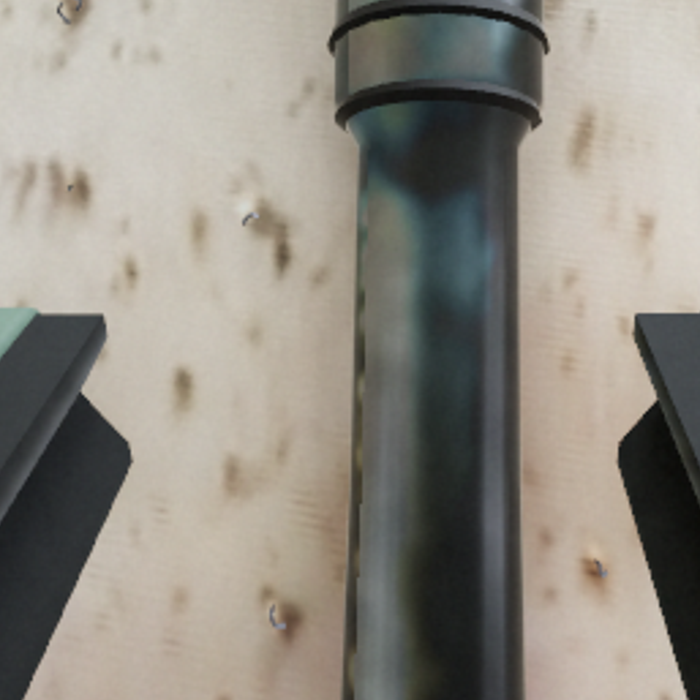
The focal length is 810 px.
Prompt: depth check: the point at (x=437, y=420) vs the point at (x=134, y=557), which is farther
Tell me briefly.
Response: The point at (x=134, y=557), by depth.

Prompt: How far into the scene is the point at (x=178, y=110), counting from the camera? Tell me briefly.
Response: Roughly 5.6 inches.

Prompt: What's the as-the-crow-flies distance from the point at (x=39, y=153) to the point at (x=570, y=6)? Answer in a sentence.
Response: I get 3.9 inches.

